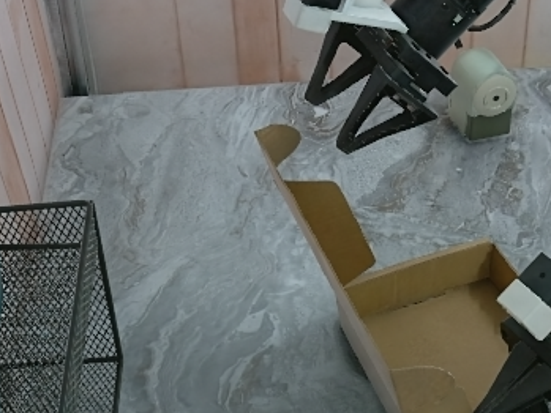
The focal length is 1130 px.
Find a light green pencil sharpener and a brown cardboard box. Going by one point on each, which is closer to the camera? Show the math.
Light green pencil sharpener: at (476, 104), depth ≈ 126.0 cm
Brown cardboard box: at (452, 371), depth ≈ 101.6 cm
Comparison: 101.6 < 126.0
Answer: brown cardboard box
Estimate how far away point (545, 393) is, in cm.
78.4
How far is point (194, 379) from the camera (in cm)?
101.9
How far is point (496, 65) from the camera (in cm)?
126.5
